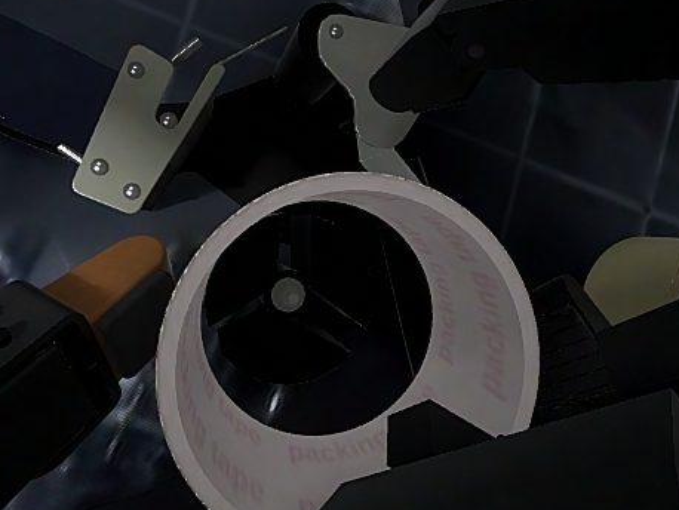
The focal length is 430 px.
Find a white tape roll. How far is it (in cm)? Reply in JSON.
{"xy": [283, 467], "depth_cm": 11.7}
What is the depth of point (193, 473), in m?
0.09
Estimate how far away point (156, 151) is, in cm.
15.1
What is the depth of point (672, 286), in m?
0.22
